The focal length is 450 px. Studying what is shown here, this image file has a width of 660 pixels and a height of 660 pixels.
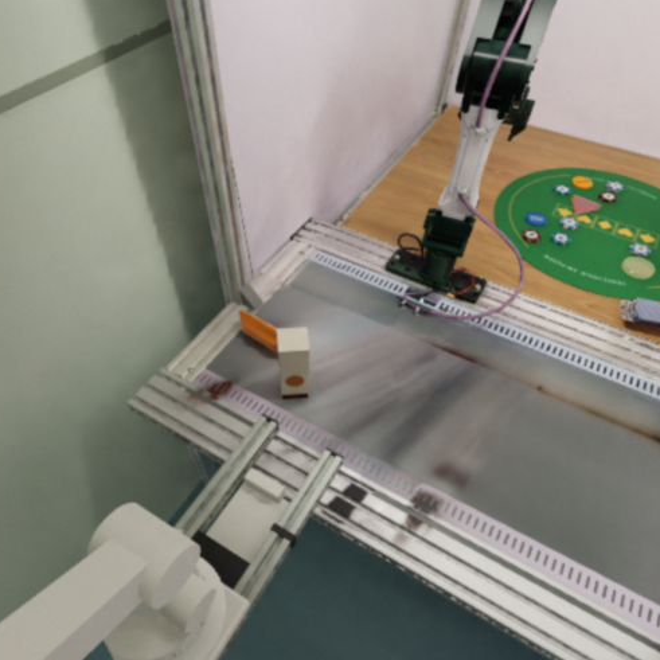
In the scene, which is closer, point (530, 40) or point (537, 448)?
point (530, 40)

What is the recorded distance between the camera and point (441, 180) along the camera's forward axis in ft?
4.025

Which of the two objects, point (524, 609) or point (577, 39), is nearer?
point (524, 609)

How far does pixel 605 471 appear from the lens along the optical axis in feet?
2.266

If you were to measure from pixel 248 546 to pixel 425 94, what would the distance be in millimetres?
1364

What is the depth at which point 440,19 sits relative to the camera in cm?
133.0

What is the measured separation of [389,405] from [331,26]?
671 mm

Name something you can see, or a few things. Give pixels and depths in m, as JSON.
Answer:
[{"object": "small carton", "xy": [291, 354], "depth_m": 0.668}]

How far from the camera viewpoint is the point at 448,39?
142.6cm

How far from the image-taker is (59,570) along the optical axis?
920 mm

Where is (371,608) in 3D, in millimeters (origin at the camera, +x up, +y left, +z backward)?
(-795, -118, -1171)

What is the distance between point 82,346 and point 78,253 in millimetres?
167

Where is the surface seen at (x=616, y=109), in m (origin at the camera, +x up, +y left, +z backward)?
(0.559, -0.749, -1.348)

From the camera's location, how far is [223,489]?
0.599m

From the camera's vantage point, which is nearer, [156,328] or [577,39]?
[156,328]

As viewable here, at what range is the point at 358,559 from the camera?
126.1cm

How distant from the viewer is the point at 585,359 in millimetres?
845

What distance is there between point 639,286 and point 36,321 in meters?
1.121
